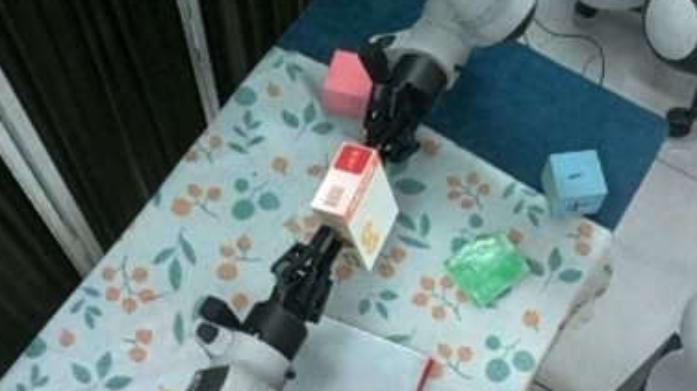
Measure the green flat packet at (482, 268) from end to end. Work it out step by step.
Actual span ≈ 9.5 cm
Edge pixels: (460, 286), (511, 246)
Span in the image = sqrt((511 - 460)^2 + (286 - 246)^2) = 65 px
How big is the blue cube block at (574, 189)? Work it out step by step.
Actual span ≈ 9.2 cm
Edge pixels: (570, 152), (578, 214)
Span in the image = sqrt((578 - 570)^2 + (214 - 152)^2) = 63 px
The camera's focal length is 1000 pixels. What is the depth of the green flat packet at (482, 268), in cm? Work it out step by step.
Depth = focal length * actual span / span in the image = 1000 * 9.5 / 65 = 146.2 cm
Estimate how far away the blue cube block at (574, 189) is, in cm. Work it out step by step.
Depth = focal length * actual span / span in the image = 1000 * 9.2 / 63 = 146.0 cm
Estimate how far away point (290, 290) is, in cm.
117.6
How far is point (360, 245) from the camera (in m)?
1.260
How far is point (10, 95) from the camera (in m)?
1.249
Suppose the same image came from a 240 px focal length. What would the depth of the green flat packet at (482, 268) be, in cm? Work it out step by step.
Depth = focal length * actual span / span in the image = 240 * 9.5 / 65 = 35.1 cm
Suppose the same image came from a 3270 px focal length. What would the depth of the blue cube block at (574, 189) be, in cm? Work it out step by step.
Depth = focal length * actual span / span in the image = 3270 * 9.2 / 63 = 477.5 cm
